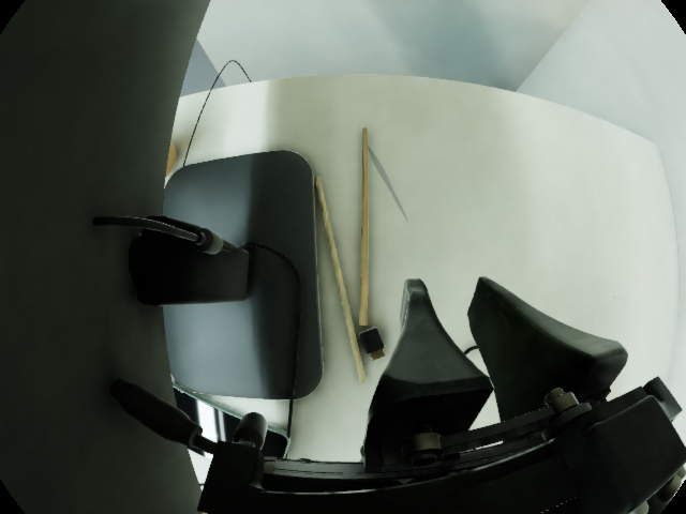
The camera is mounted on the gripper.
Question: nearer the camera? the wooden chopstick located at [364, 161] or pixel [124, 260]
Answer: pixel [124, 260]

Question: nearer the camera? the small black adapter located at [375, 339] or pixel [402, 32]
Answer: small black adapter located at [375, 339]

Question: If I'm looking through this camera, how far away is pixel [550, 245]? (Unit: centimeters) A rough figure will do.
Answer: 24

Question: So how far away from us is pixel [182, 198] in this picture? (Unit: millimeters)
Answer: 241

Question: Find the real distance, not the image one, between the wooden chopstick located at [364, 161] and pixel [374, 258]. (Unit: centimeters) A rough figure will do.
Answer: 9

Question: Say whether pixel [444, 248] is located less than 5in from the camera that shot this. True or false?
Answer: false

